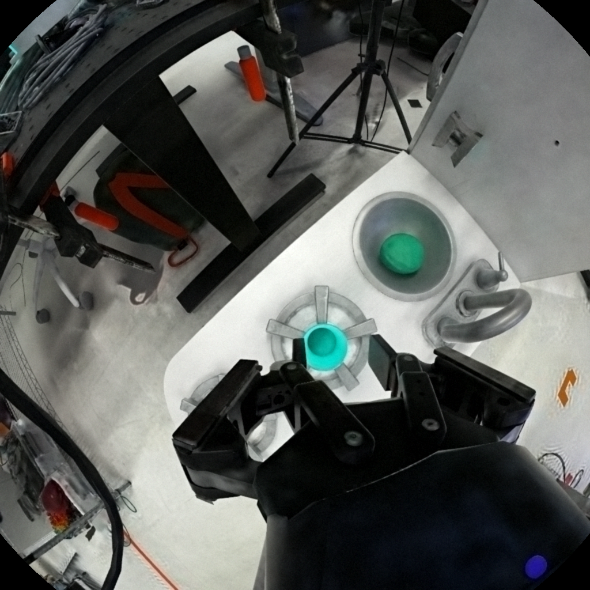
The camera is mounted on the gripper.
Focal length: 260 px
Can you tell how far the teal cup at pixel (328, 356) is from the camera?
Answer: 316 mm
How far into the scene is point (291, 19), counting from the camera?
Answer: 660 mm
Along the viewing direction, how far away is the sink faucet at pixel (517, 311)?
Answer: 168 mm
What's the distance to point (237, 266) from the camera position?
Answer: 797 mm
I need to know which of the office chair at pixel (47, 254) and point (237, 311) is farther from the camera.
Answer: the office chair at pixel (47, 254)
Which is nearer in depth, the green ball at pixel (401, 253) or point (442, 372)?
Answer: point (442, 372)
Is point (167, 165) at a shallower depth than point (246, 55)?
Answer: nope
Measure how far the green ball at pixel (401, 253) and the faucet handle at pixel (490, 280) are from each other.
Answer: 137 mm
